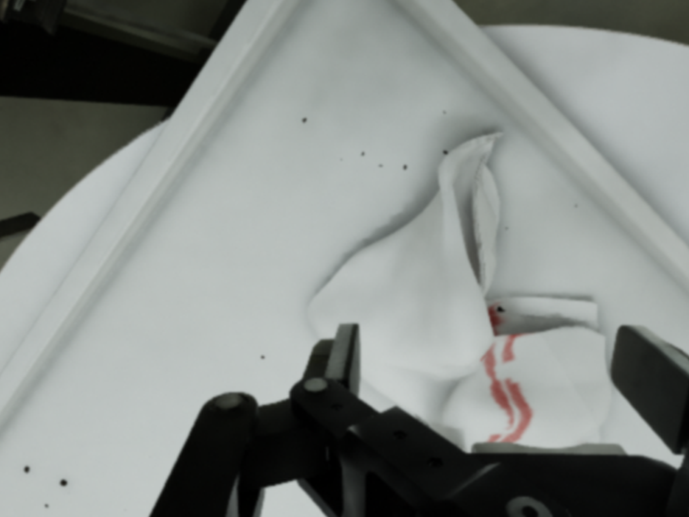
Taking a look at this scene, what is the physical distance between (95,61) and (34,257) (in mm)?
314

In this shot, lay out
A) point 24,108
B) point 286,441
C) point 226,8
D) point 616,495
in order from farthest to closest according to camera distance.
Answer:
1. point 24,108
2. point 226,8
3. point 286,441
4. point 616,495

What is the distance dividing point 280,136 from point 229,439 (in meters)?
0.222

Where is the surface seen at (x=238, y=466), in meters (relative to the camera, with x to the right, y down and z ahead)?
(-0.019, 0.039, 0.087)

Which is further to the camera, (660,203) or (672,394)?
(660,203)

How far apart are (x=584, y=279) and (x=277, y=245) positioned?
0.663 ft

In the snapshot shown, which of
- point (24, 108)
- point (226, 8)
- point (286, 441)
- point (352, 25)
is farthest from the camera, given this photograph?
point (24, 108)

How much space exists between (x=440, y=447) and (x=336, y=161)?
0.229 m

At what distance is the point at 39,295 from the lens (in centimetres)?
33.9

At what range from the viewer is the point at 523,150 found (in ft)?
0.901

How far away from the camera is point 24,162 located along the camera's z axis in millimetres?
1067

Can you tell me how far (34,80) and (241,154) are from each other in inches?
12.65

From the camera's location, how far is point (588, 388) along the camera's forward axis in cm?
28.5

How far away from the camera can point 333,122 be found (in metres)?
0.281

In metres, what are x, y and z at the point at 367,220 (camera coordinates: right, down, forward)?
(0.016, -0.024, 0.296)

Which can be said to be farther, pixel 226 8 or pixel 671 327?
pixel 226 8

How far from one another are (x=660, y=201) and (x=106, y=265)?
35.1cm

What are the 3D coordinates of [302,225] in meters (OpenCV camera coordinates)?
(-0.025, -0.021, 0.301)

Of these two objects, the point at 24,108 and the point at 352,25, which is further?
the point at 24,108

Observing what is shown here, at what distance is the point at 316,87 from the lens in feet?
0.909

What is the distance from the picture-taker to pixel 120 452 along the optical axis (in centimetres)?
36.5

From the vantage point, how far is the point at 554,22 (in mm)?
884

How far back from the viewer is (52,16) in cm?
28.4
